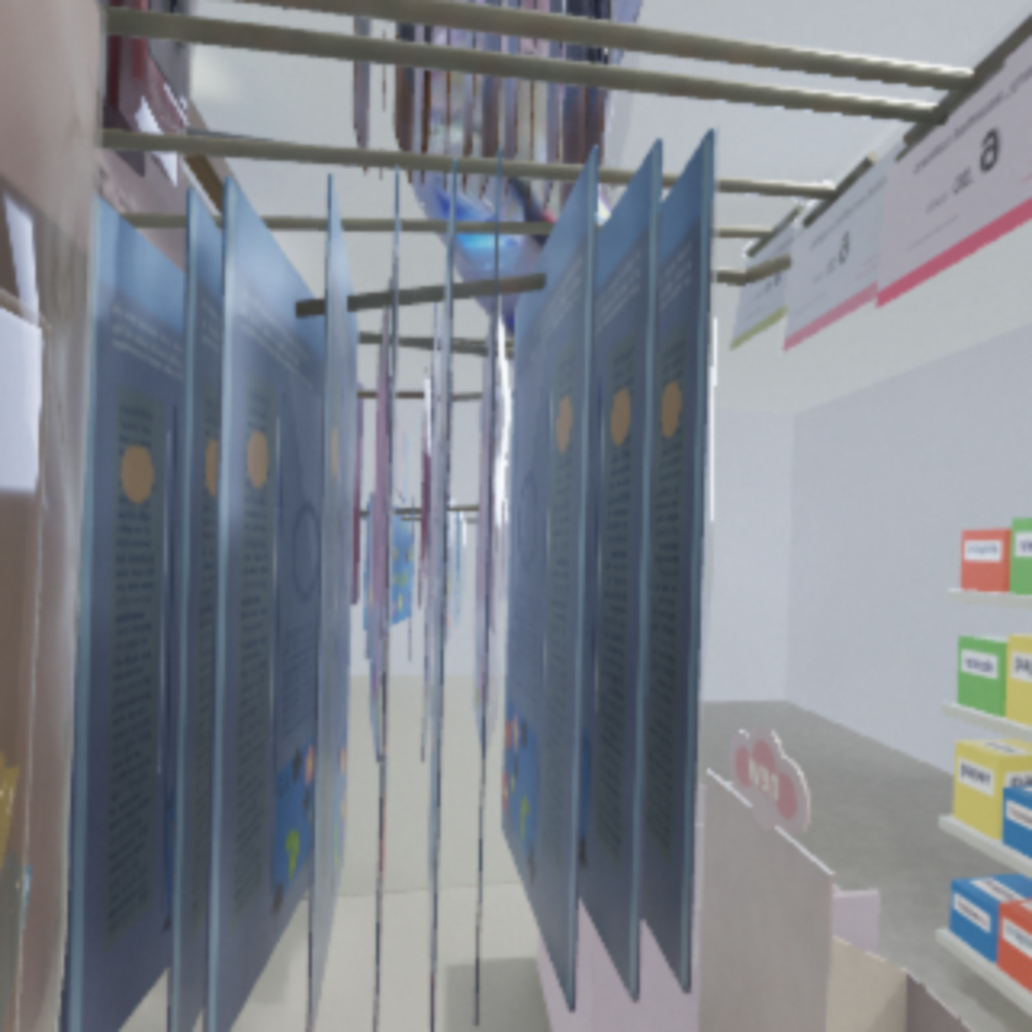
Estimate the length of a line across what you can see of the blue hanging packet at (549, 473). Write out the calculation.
Real size ≈ 18.8 cm
Endpoints: (537, 928), (557, 218)
Size in the image = √((557 − 537)² + (928 − 218)²) = 710 px
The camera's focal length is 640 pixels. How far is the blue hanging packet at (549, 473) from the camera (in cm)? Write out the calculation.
Depth = focal length × real size ÷ size in the image = 640 × 18.8 ÷ 710 = 16.9 cm
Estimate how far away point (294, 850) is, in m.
0.192
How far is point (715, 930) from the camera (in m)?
0.282
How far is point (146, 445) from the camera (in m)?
0.156
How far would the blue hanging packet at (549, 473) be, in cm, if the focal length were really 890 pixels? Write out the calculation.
Depth = focal length × real size ÷ size in the image = 890 × 18.8 ÷ 710 = 23.6 cm
